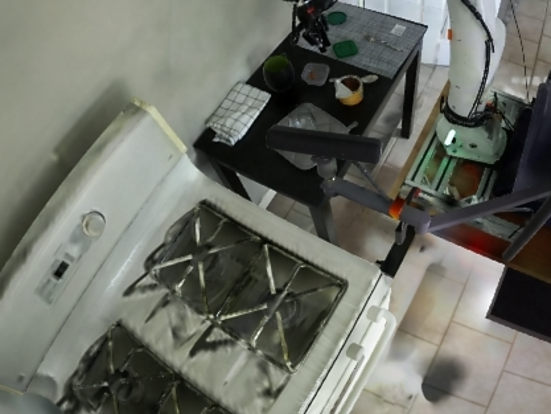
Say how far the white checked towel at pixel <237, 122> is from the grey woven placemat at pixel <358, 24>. Roughly 2 feet.
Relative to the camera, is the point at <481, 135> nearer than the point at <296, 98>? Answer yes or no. yes
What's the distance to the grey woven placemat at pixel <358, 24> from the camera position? Maybe 5 feet.
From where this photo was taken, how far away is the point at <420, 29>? Depth: 4 feet.
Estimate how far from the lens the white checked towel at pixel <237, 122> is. Depth: 4 feet.
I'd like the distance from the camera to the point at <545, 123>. The camera is 3 feet from the point at <545, 123>.
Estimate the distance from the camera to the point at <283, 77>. Estimated at 4 feet.
